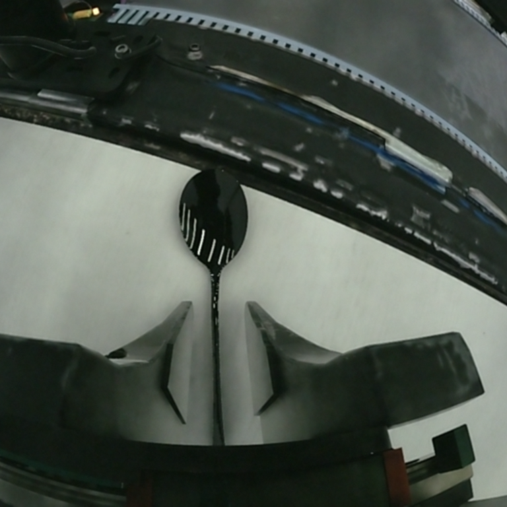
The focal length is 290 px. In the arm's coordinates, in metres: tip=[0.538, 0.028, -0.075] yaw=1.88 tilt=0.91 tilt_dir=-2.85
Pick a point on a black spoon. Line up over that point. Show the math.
Black spoon: pixel (202, 216)
Going straight down, the gripper lands at: (216, 299)
Gap right in the picture ~ -0.008 m
Gap up in the picture ~ 0.047 m
Picture right, in the arm's axes = (cos(yaw), sin(yaw)) = (cos(1.88), sin(1.88)) = (-0.304, 0.953)
Picture up, in the arm's axes = (-sin(yaw), cos(yaw)) = (-0.953, -0.304)
Move = gap right * picture right + gap up * picture up = -0.008 * (-0.304, 0.953) + 0.047 * (-0.953, -0.304) = (-0.042, -0.022) m
Goal = tip + move = (0.538, 0.028) + (-0.042, -0.022) = (0.496, 0.006) m
Distance to move = sqrt((-0.042)**2 + (-0.022)**2) = 0.047 m
Lined up already (within 0.02 m)? 0.047 >= 0.02, so no
